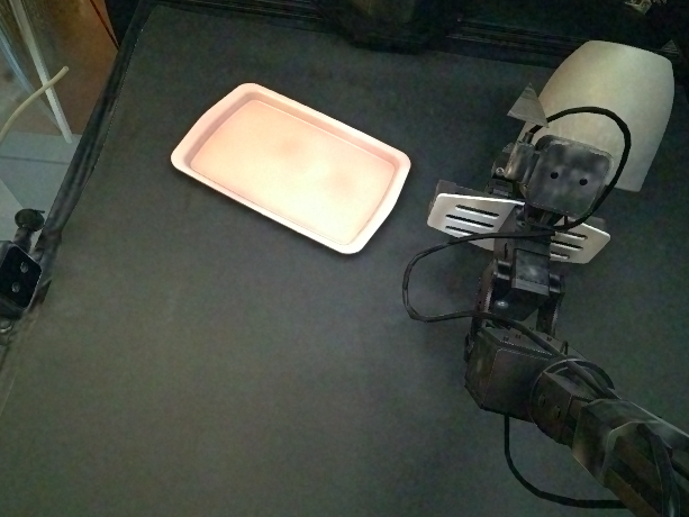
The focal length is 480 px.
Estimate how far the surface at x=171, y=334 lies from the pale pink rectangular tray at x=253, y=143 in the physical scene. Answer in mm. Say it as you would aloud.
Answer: two hundred twenty-four millimetres
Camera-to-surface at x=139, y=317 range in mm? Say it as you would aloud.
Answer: four hundred five millimetres
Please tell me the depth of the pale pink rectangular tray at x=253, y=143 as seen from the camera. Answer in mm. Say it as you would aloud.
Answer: five hundred fourteen millimetres
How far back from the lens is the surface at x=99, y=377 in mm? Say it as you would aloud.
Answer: three hundred seventy-seven millimetres
